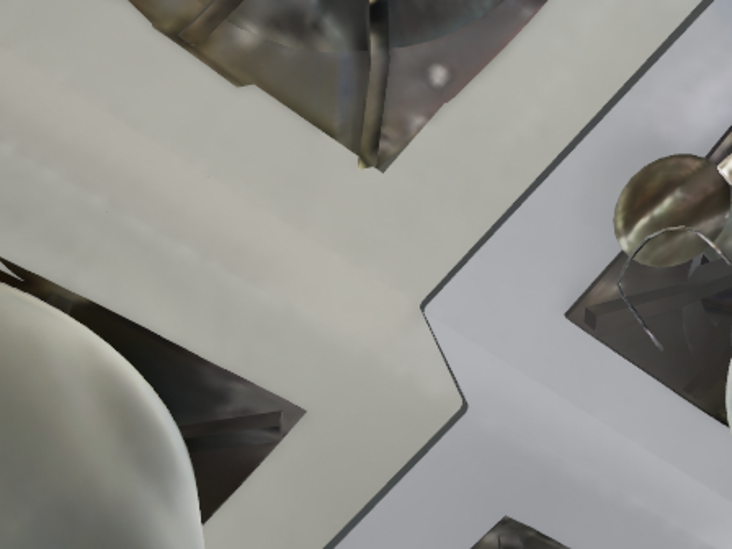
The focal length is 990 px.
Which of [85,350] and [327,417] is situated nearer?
[85,350]

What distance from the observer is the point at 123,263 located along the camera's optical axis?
0.49 meters

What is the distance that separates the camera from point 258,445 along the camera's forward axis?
0.56 meters

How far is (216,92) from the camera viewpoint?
1.843ft

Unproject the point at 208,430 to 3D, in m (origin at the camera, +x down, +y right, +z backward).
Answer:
(0.086, -0.087, -0.545)

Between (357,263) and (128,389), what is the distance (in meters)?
0.21

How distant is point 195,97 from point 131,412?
19.3 cm

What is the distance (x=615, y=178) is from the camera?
0.65 metres

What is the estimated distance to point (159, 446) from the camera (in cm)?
47.0

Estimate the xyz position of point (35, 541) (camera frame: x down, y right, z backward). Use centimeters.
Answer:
(9.3, -11.5, -34.6)

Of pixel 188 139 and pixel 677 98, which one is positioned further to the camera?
pixel 677 98

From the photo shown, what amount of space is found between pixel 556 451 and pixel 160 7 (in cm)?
36.3

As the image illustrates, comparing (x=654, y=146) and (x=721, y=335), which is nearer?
(x=654, y=146)

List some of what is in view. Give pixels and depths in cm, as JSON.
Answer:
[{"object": "long-handled utensil", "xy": [641, 200], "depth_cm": 63.3}]

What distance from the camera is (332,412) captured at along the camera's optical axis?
567 millimetres

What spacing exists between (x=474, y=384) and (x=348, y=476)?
100mm

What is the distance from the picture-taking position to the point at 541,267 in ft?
2.22

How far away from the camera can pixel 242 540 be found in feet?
1.99
